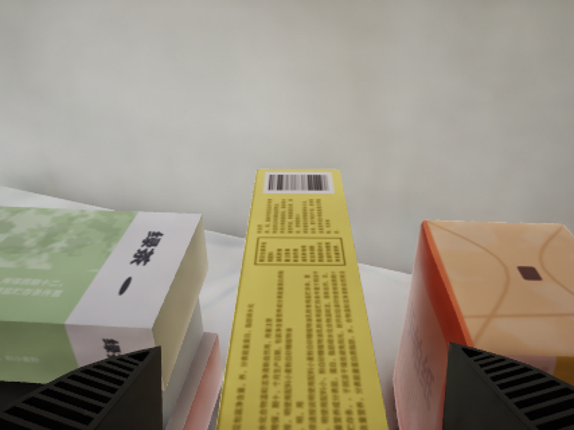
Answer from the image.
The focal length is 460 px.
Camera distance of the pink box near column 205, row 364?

22.5 centimeters

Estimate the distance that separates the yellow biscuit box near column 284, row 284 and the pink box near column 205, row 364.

9.3 centimeters

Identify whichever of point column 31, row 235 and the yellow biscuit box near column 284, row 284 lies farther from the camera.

point column 31, row 235

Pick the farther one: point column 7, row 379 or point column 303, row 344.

point column 7, row 379

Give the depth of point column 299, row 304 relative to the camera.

14.8 centimeters

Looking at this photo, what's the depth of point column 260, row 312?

14.5 centimeters

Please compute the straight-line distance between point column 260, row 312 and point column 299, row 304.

1.3 centimeters

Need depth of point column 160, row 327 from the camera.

15.9 centimeters

